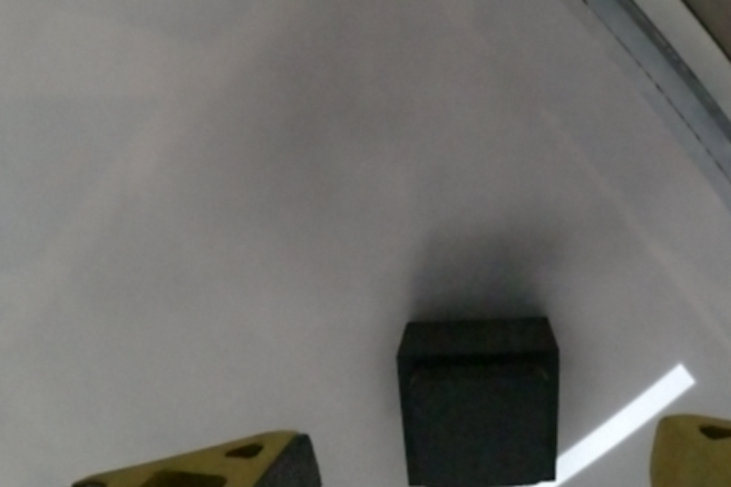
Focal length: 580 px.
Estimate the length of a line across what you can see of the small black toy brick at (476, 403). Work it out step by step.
Real span ≈ 3.2 cm
Opposite edges: (400, 407), (559, 400)
Apparent span = √((559 - 400)² + (407 - 400)²) = 159 px
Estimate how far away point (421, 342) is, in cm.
11.7
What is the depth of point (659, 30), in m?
0.127
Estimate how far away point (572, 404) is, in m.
0.132
